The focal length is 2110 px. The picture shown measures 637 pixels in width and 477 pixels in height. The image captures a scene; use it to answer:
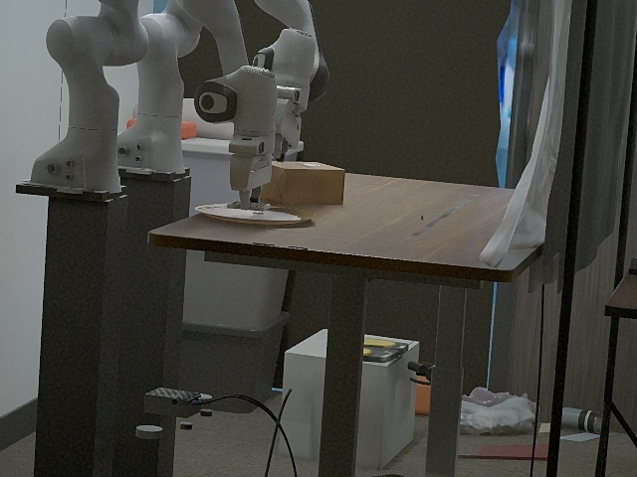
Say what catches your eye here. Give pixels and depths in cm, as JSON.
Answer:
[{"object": "white plate", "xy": [289, 217], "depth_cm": 456.6}, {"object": "red mat", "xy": [477, 454], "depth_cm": 621.2}]

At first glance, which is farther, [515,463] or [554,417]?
[515,463]

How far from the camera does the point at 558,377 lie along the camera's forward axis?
4.202 meters

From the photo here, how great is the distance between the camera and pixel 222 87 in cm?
444.5

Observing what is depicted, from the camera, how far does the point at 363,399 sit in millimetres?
5976

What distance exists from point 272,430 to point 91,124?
6.356 ft

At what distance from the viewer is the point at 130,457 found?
525.4 centimetres

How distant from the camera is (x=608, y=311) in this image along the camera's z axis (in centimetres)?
400.4

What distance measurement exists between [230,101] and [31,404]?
6.389 feet

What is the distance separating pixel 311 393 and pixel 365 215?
1400 mm

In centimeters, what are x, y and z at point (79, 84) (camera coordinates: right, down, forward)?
(-52.7, -33.8, 465.2)

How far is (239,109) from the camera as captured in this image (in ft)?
14.556

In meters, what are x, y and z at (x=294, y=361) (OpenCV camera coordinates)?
(-0.070, 0.351, 6.040)

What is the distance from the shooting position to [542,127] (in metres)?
4.105

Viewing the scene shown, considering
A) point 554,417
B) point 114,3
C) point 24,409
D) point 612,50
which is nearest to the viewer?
point 554,417

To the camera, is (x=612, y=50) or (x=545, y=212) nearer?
(x=545, y=212)

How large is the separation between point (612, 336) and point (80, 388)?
4.834ft

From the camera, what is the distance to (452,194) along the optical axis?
5273 mm
